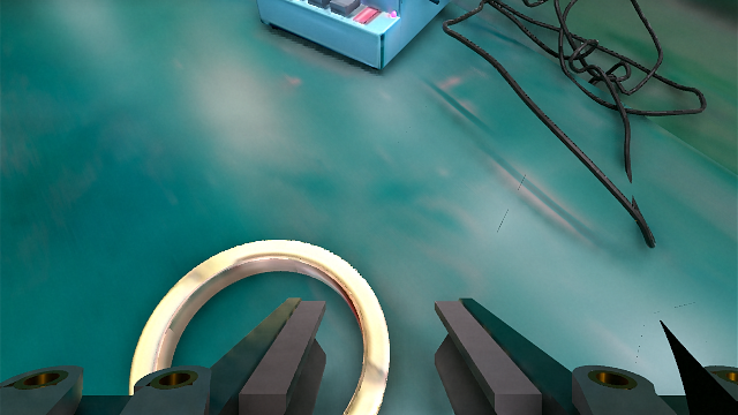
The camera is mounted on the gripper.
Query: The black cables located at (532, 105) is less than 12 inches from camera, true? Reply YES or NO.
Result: YES
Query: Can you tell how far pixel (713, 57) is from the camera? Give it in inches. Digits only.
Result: 12.1
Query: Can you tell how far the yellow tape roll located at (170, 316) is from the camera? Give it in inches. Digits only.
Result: 6.4
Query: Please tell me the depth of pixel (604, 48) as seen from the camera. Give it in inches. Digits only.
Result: 12.0
